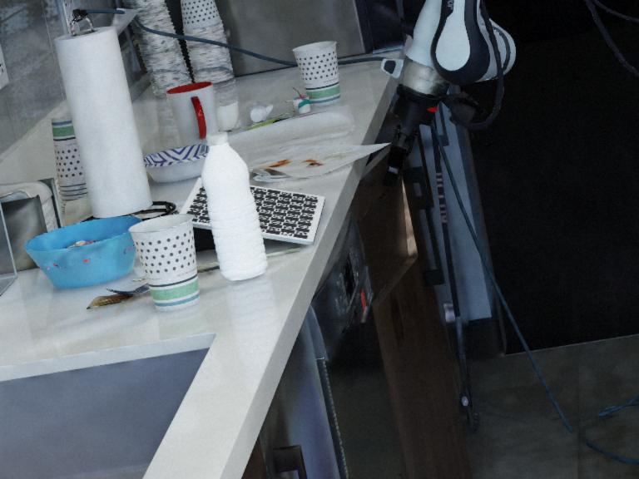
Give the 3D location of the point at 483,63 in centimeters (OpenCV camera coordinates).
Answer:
(27.0, -28.9, 376.5)

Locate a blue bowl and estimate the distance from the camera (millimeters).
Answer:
(37, 247), 3359 millimeters

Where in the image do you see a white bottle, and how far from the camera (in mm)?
(228, 230), 3106 mm

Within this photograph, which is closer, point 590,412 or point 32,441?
point 32,441

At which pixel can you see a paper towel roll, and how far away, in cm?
[110,101], 349.4 cm

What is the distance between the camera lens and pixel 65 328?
3.068 m

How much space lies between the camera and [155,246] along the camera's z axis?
301.4 centimetres

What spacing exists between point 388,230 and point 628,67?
63.3cm

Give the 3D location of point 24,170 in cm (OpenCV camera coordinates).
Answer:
(-51.5, -12.1, 400.4)

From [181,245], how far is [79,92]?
1.821ft

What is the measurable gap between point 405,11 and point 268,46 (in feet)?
1.013

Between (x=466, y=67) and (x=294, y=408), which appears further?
(x=466, y=67)

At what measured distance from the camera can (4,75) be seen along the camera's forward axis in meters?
4.027

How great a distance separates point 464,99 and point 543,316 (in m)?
2.068

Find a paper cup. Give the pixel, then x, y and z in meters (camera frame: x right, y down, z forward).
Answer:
[175,270], at (-0.189, 0.041, 3.025)

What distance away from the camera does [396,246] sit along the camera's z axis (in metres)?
4.062

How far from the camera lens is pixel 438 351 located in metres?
4.188

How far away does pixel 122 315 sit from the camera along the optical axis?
3074 mm

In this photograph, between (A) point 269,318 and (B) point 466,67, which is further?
(B) point 466,67

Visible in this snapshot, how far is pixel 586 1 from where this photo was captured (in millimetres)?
3528

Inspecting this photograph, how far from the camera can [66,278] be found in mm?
3276
